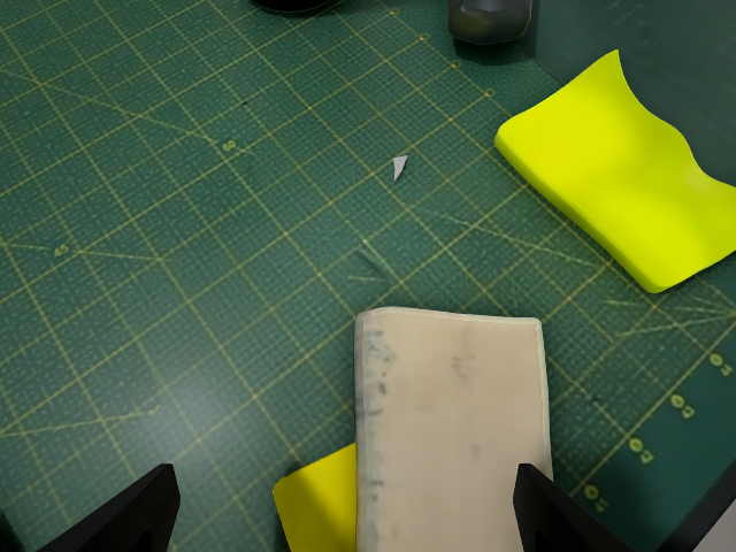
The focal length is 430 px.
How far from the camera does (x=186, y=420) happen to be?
6.55 inches

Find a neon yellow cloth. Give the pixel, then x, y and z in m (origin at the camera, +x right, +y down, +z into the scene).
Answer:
(623, 148), at (0.121, -0.060, 0.203)

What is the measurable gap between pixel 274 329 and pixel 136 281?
0.065m

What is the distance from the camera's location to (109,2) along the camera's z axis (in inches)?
9.73

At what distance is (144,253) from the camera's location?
0.191 meters

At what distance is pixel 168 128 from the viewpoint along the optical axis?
0.216 meters

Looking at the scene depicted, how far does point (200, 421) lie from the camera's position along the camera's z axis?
0.166m

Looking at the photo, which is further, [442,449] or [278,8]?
[278,8]

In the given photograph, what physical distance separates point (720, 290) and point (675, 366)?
42 millimetres

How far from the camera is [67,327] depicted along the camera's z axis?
7.07 inches

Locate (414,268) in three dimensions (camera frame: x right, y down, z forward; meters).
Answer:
(0.020, -0.003, 0.189)

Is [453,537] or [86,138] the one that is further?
[86,138]

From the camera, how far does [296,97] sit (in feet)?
0.730

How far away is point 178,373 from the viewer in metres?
0.173

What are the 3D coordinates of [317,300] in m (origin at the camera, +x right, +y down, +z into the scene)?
(-0.021, 0.011, 0.184)

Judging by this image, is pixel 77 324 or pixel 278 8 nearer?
pixel 77 324

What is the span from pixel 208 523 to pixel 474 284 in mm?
137

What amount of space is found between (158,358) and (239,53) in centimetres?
16.6
